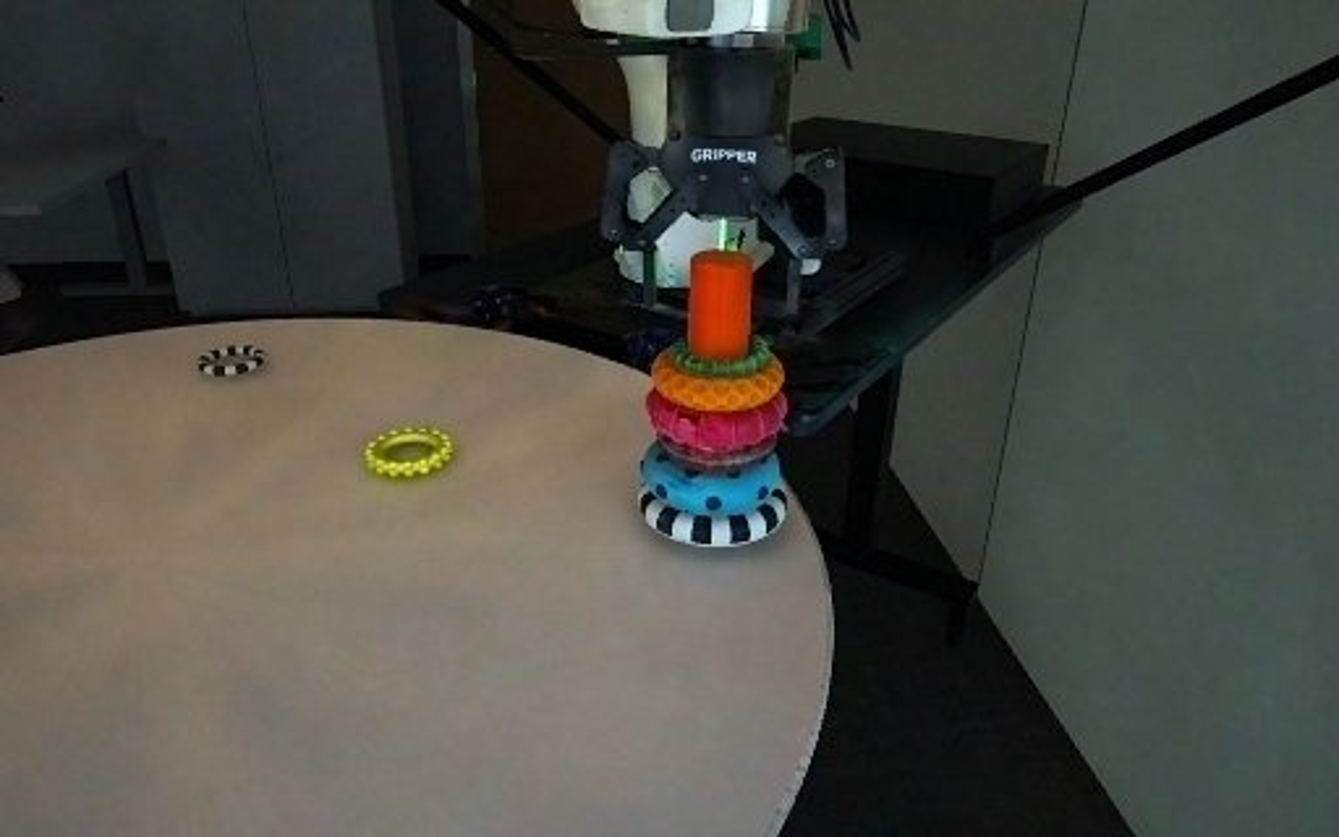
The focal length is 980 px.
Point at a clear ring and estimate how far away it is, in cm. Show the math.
Pixel: (741, 461)
Endpoints: (661, 452), (771, 454)
Span in the image = sqrt((771 - 661)^2 + (454 - 452)^2) = 110 px
True span: about 7.3 cm
Depth = focal length * true span / span in the image = 980 * 7.3 / 110 = 65.0 cm
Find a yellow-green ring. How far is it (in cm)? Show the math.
Pixel: (430, 461)
Endpoints: (364, 451), (452, 451)
Span in the image = 452 - 364 = 88 px
True span: about 6.9 cm
Depth = focal length * true span / span in the image = 980 * 6.9 / 88 = 76.8 cm
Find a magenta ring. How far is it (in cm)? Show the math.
Pixel: (725, 427)
Endpoints: (651, 417), (781, 422)
Span in the image = sqrt((781 - 651)^2 + (422 - 417)^2) = 130 px
True span: about 8.6 cm
Depth = focal length * true span / span in the image = 980 * 8.6 / 130 = 64.8 cm
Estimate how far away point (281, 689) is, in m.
0.55
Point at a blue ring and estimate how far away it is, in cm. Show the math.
Pixel: (673, 479)
Endpoints: (643, 475), (773, 487)
Span in the image = sqrt((773 - 643)^2 + (487 - 475)^2) = 131 px
True span: about 8.9 cm
Depth = focal length * true span / span in the image = 980 * 8.9 / 131 = 66.6 cm
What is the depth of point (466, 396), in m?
0.89
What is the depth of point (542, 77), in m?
1.53
